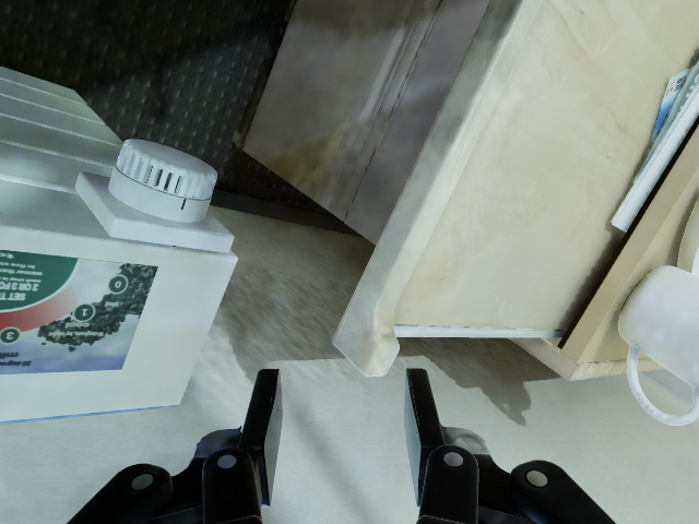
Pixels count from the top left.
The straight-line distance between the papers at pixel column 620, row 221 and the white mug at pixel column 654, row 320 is 9.0 cm.
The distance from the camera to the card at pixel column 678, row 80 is 40.0 cm.
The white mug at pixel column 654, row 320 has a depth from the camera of 43.8 cm.
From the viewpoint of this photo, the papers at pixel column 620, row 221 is 45.0 cm away.
